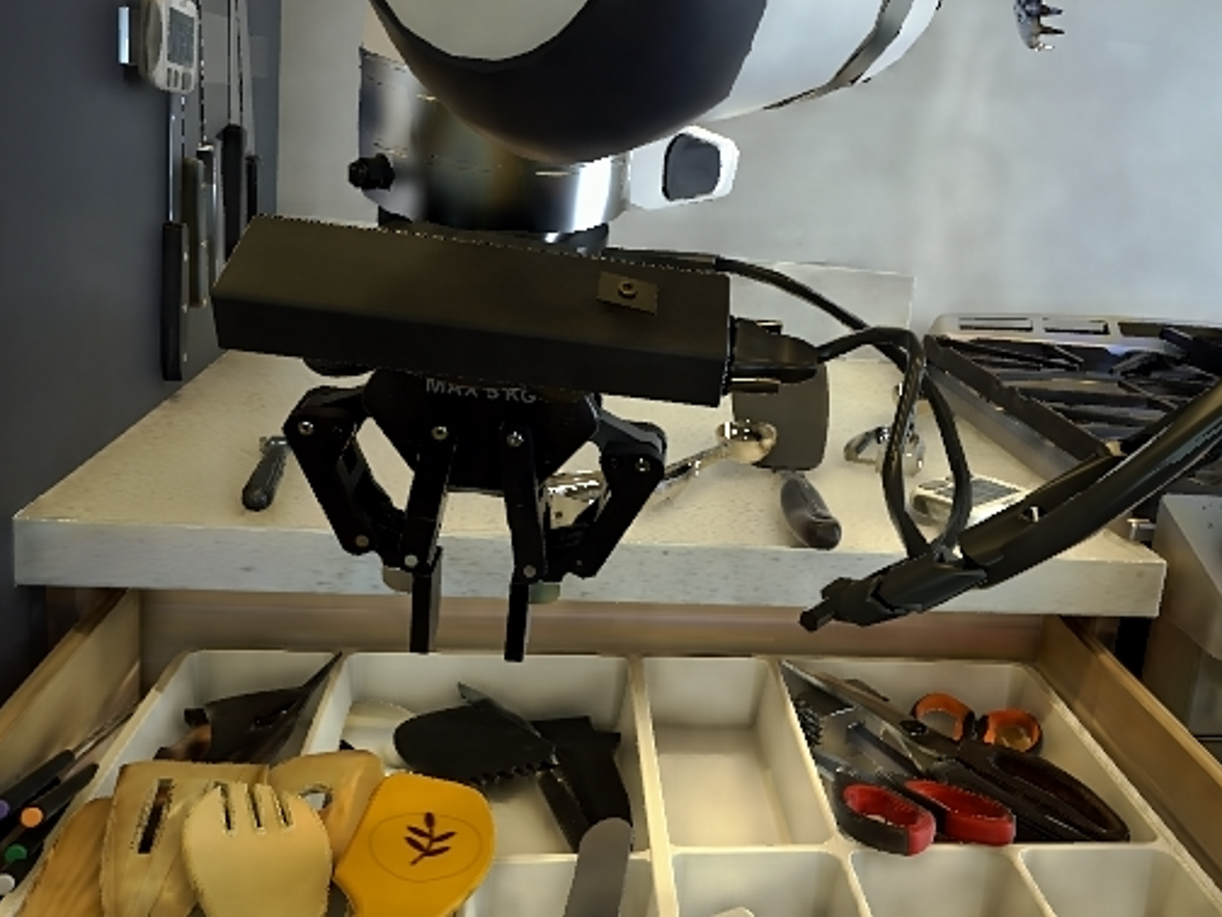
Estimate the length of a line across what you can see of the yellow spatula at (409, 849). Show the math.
Actual span ≈ 6.5 cm
Edge pixels: (358, 825), (479, 883)
Span in the image = √((479 − 358)² + (883 − 825)²) = 134 px
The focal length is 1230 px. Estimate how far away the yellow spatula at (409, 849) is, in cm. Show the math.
Depth = focal length × actual span / span in the image = 1230 × 6.5 / 134 = 59.7 cm
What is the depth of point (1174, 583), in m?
0.792
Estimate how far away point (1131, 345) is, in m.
1.386
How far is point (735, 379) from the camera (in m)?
0.343
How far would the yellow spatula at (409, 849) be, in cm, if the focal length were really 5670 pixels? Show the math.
Depth = focal length × actual span / span in the image = 5670 × 6.5 / 134 = 275.0 cm
